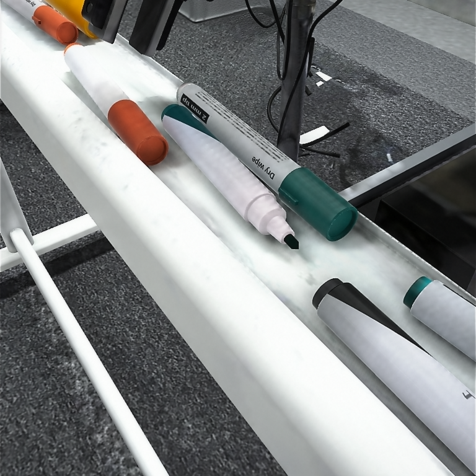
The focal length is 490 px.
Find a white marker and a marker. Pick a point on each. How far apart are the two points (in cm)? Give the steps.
White marker: pixel (89, 69), depth ≈ 30.7 cm
Marker: pixel (359, 317), depth ≈ 17.1 cm
Difference in the image plane ≈ 18.9 cm
Depth difference = 30.7 - 17.1 = 13.6 cm
Distance = √(difference in the image plane² + depth difference²) = √(18.9² + 13.6²) = 23.3 cm
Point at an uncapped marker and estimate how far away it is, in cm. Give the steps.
Pixel: (230, 169)
Edges: (219, 191), (244, 165)
Span in the image = √((244 - 219)² + (191 - 165)²) = 36 px
True span ≈ 1.7 cm
Depth = focal length · true span / span in the image = 490 · 1.7 / 36 = 23.1 cm
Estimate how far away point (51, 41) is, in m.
0.379
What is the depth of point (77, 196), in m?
0.277
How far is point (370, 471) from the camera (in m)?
0.129
